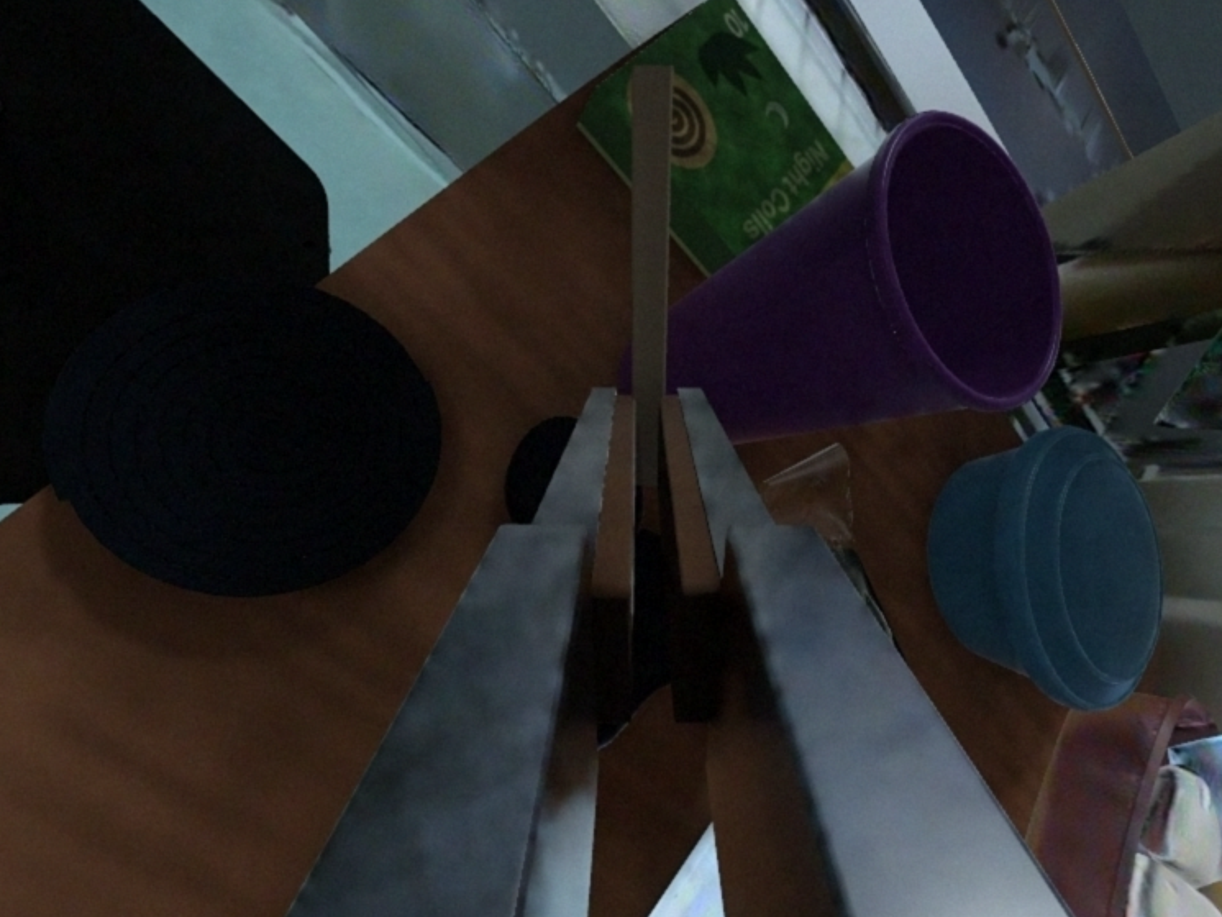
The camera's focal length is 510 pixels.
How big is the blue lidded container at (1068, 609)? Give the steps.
Actual span ≈ 16.4 cm
Edges: (948, 624), (1156, 534)
Span in the image = sqrt((1156 - 948)^2 + (624 - 534)^2) = 227 px
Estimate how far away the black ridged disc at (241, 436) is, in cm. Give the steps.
Actual span ≈ 11.7 cm
Edges: (241, 277), (241, 597)
Span in the image = 597 - 277 = 320 px
Distance = focal length * actual span / span in the image = 510 * 11.7 / 320 = 18.6 cm
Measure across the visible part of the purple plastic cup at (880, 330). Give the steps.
Actual span ≈ 7.9 cm
Edges: (790, 217), (945, 411)
Span in the image = sqrt((945 - 790)^2 + (411 - 217)^2) = 248 px
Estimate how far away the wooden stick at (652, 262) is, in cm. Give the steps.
Actual span ≈ 5.6 cm
Edges: (652, 66), (652, 485)
Span in the image = 485 - 66 = 419 px
Distance = focal length * actual span / span in the image = 510 * 5.6 / 419 = 6.8 cm
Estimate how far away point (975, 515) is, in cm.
35.1
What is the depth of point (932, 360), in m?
0.132
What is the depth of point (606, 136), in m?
0.281
